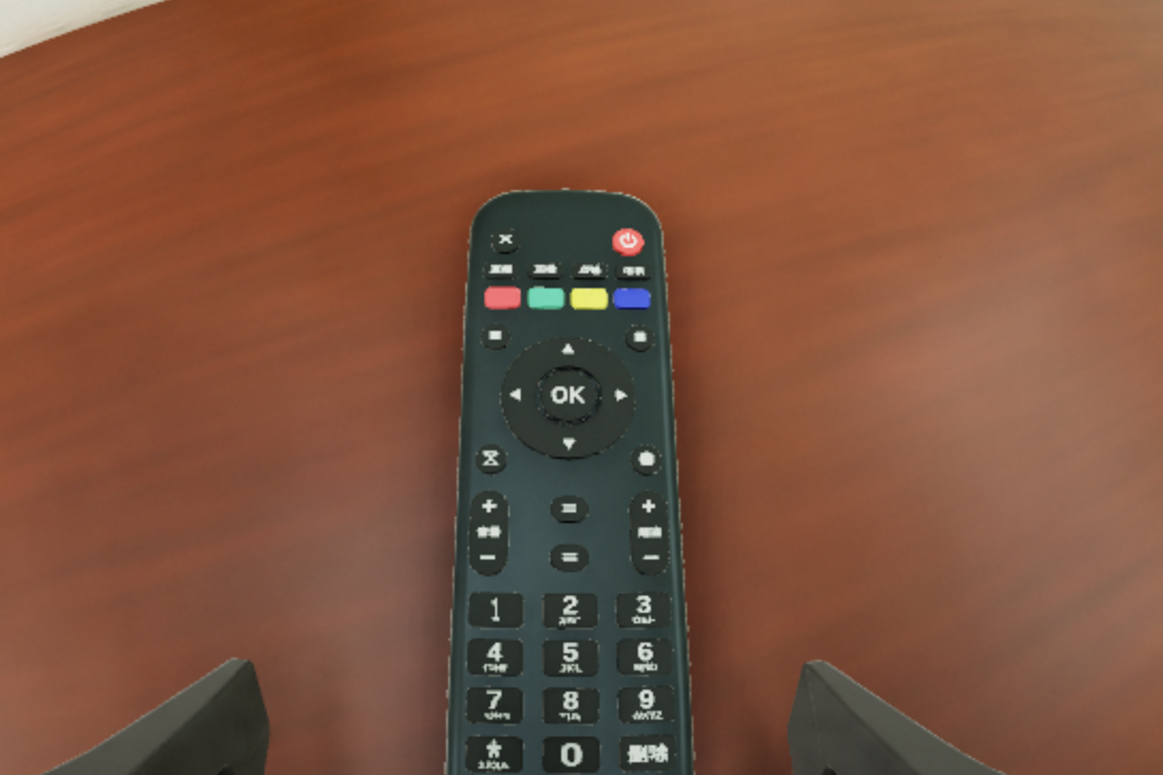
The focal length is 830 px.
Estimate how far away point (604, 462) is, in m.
0.154
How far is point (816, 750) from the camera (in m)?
0.096
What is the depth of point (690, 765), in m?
0.129
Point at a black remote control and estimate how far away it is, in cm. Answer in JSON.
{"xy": [540, 306], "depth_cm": 16.8}
